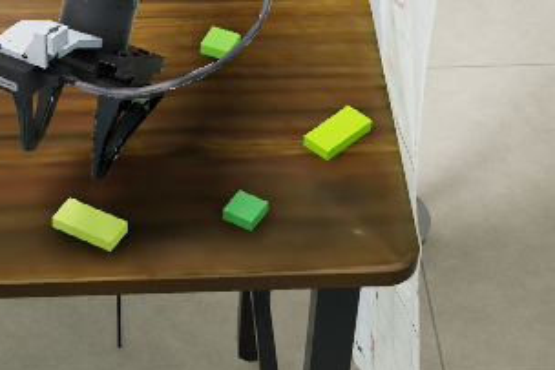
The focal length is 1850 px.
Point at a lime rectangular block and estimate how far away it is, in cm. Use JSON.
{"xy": [75, 214], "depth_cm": 150.7}
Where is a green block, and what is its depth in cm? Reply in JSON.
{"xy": [243, 203], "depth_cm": 151.1}
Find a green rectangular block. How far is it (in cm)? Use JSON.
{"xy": [344, 124], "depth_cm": 157.4}
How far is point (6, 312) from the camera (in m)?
2.443
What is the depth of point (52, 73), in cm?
135.7
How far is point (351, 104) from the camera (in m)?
1.608
